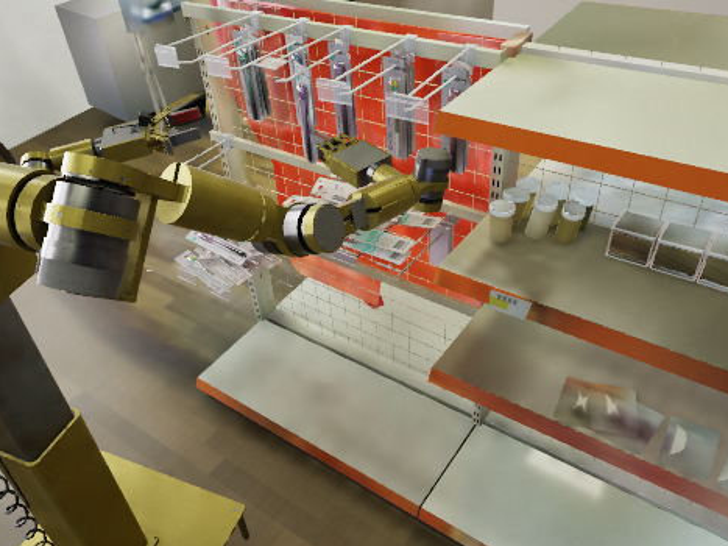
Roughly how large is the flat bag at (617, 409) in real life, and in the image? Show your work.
Real span ≈ 9.3 cm
Opposite edges: (591, 409), (637, 409)
Span in pixels = 637 − 591 = 46 px
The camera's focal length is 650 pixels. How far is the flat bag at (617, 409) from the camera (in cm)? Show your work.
Distance = focal length × real span / span in pixels = 650 × 9.3 / 46 = 131.4 cm
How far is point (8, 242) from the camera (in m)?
0.787
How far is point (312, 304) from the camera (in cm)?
248.9
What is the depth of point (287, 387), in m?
2.183
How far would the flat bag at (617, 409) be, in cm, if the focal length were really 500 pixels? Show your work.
Distance = focal length × real span / span in pixels = 500 × 9.3 / 46 = 101.1 cm
